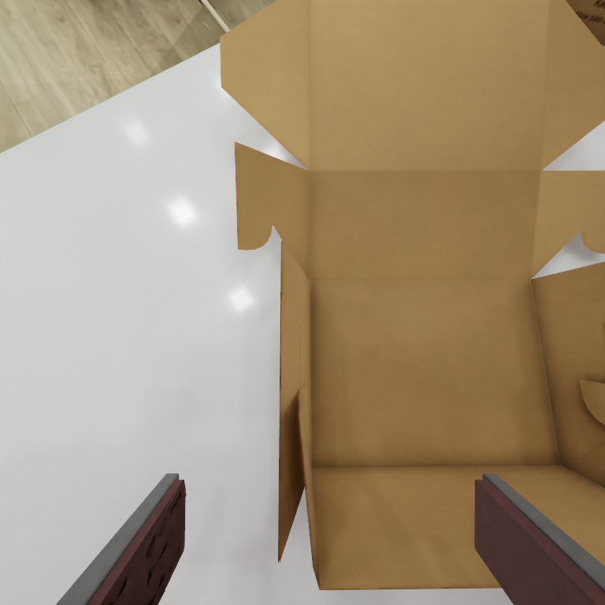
pixel column 533, row 60-pixel column 108, row 588 closer to camera: pixel column 108, row 588
pixel column 321, row 353-pixel column 424, row 510 closer to camera: pixel column 424, row 510
pixel column 321, row 353 to pixel column 533, row 60 dist: 24.6 cm
